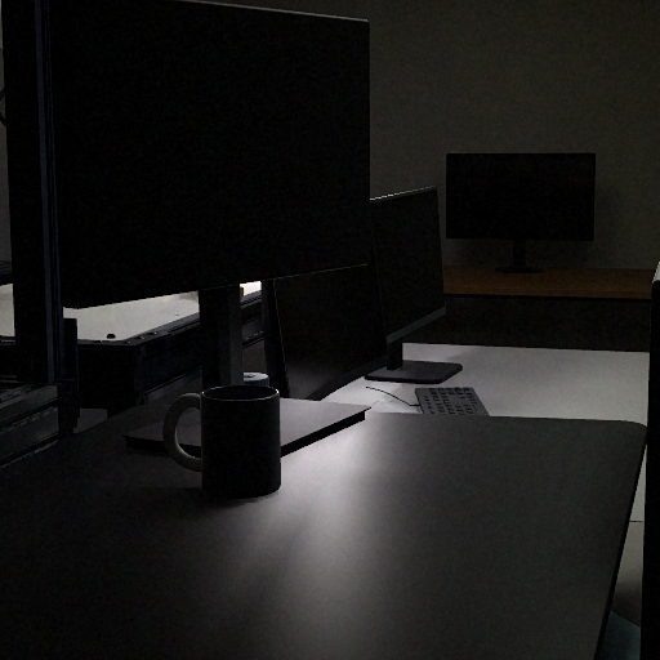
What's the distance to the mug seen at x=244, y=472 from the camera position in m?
1.26 m.
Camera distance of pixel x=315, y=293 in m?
2.22 m.
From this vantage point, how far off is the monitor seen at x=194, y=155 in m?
1.43 m.
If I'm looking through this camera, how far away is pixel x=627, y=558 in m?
1.64 m.
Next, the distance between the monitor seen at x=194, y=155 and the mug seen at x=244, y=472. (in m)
0.39 m.
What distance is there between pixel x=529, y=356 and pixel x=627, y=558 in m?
1.51 m.
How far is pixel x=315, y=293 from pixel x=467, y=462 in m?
0.87 m.
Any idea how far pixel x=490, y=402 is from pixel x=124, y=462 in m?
1.31 m.
